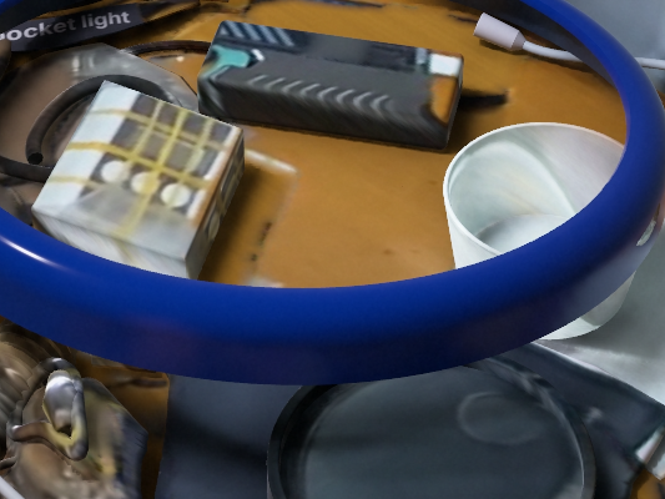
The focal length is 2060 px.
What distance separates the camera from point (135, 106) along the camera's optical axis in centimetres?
69.2

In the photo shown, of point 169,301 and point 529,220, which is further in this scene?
point 529,220

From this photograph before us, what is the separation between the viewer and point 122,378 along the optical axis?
0.630 metres

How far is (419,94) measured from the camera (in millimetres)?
701

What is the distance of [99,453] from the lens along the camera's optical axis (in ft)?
1.919

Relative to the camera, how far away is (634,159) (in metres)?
0.633

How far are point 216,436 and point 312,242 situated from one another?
9.1 centimetres

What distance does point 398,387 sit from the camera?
1.987 feet

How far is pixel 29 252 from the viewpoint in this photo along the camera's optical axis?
58.1 centimetres

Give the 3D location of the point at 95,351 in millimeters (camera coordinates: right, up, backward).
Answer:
(-66, -28, -578)

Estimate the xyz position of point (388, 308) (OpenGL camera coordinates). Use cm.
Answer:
(1.5, -1.6, -56.7)

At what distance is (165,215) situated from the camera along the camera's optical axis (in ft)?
2.142

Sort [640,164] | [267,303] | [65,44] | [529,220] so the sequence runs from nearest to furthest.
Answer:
[267,303] < [640,164] < [529,220] < [65,44]

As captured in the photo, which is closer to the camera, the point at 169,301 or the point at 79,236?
the point at 169,301

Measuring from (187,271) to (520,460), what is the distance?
127mm

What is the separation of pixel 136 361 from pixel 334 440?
0.204 ft

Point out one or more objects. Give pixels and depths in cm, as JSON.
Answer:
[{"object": "white cable", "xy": [495, 30], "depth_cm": 74.2}, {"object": "black rectangular box", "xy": [342, 95], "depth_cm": 70.0}, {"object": "blue ring", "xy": [94, 314], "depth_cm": 57.2}]
